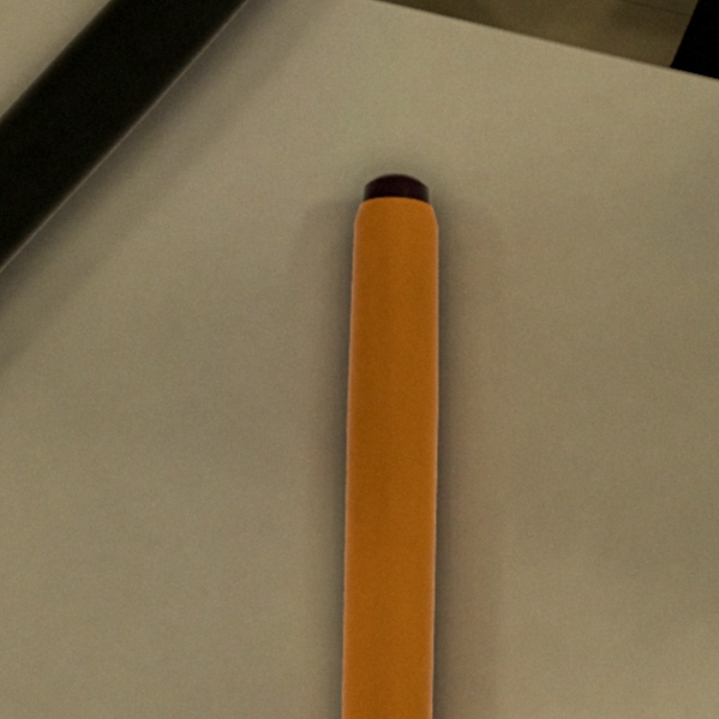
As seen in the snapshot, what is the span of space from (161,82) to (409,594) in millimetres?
65

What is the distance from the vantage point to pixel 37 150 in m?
0.101

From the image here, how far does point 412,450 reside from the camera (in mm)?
94

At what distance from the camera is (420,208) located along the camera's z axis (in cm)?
9.8

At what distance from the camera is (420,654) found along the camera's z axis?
9.2 centimetres

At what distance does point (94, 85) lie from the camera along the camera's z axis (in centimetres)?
10.1

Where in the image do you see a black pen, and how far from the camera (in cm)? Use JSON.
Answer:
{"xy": [51, 135], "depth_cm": 10.1}

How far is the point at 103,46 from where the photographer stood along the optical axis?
0.100m

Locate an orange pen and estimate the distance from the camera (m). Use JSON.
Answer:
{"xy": [411, 339], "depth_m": 0.095}

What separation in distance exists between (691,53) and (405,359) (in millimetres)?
450

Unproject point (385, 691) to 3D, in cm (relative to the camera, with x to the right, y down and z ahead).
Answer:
(0.3, 3.7, 9.1)

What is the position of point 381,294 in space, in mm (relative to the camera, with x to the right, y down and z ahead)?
(3, -7, 96)

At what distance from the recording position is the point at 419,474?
0.094m

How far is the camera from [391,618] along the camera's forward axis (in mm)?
92

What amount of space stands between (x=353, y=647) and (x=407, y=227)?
0.048m
